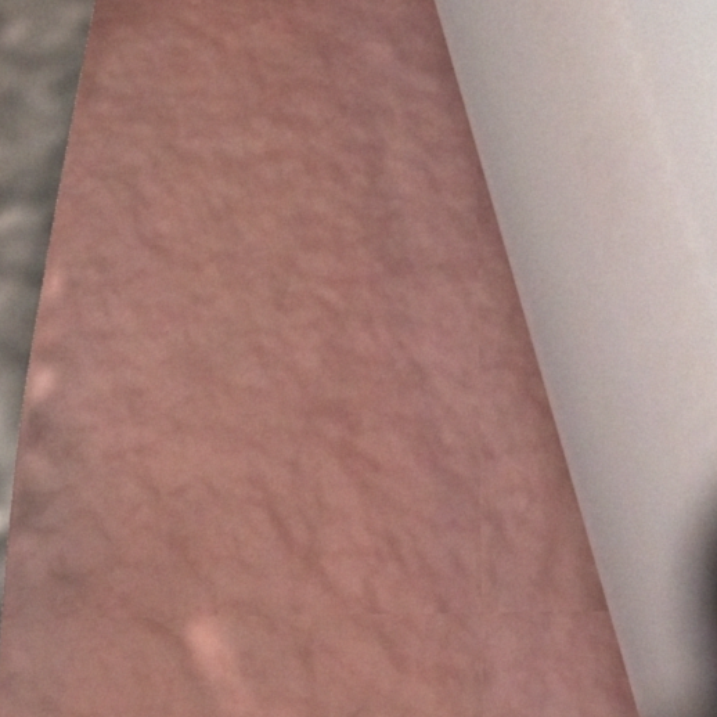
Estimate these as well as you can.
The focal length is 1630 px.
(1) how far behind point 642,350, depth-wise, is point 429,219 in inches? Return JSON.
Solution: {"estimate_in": 1.4}
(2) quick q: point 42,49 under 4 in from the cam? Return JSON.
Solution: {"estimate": false}
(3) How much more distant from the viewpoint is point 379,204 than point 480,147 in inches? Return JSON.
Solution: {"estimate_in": 0.8}
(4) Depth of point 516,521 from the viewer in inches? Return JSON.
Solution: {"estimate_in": 4.2}
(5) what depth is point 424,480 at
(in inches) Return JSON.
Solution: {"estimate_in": 4.3}
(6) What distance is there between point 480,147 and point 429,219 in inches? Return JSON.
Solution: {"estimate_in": 0.8}
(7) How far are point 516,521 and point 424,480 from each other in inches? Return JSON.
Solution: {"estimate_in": 0.3}
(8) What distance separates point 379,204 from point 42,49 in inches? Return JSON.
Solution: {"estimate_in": 1.2}
